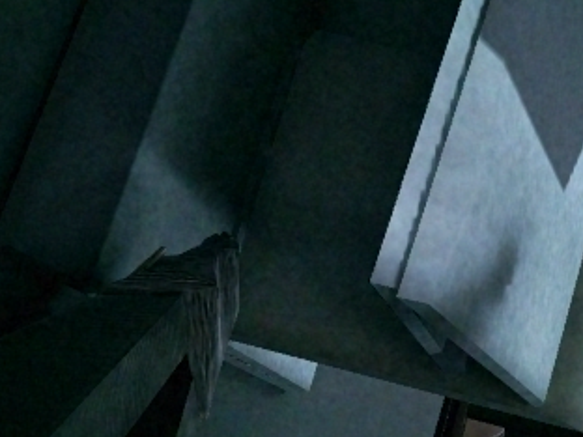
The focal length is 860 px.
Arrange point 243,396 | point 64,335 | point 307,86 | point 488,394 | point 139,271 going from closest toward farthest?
point 64,335 < point 139,271 < point 488,394 < point 307,86 < point 243,396

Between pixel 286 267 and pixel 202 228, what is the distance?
0.02 m

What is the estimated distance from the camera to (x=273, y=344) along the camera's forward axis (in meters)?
0.19

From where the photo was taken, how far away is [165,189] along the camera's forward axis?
0.531 ft

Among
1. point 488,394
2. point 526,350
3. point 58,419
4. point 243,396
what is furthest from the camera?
point 243,396

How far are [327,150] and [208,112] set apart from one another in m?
0.04

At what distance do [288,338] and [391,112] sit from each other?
0.06 m

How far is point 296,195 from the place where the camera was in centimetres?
19.5

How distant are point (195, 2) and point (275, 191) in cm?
5.2

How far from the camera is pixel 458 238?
0.12 m

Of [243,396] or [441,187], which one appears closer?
[441,187]

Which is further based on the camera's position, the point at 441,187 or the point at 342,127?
the point at 342,127

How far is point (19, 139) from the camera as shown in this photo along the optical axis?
0.423 ft

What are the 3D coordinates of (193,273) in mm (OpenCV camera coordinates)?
(-14, 8, 127)

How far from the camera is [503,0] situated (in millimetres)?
120

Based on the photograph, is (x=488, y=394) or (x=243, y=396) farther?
(x=243, y=396)

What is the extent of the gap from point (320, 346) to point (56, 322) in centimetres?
8.7

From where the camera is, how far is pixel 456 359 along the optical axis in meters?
0.17

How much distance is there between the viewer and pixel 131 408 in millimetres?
100

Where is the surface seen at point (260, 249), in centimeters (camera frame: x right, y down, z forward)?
(-0.7, 0.7, 19.3)

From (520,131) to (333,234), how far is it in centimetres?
6.8

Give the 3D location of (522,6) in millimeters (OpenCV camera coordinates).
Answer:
(34, -31, 123)

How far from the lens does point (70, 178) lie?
0.13 m
